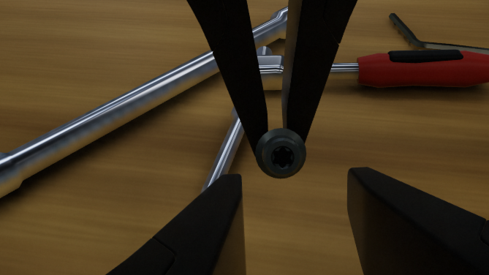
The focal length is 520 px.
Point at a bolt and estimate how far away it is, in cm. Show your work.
Location: (289, 152)
Opposite edges: (262, 135), (298, 171)
Size in pixels = sqrt((298 - 262)^2 + (171 - 135)^2) = 51 px
Physical size ≈ 1.3 cm
Distance from the camera = focal length * physical size / size in pixels = 520 * 1.3 / 51 = 13.3 cm
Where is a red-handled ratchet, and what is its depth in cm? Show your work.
Location: (389, 63)
Opposite edges: (411, 50), (411, 85)
Size in pixels = 85 - 50 = 35 px
Physical size ≈ 2.1 cm
Distance from the camera = focal length * physical size / size in pixels = 520 * 2.1 / 35 = 31.2 cm
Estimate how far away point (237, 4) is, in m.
0.123
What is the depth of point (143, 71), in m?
0.347
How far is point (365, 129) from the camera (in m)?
0.280
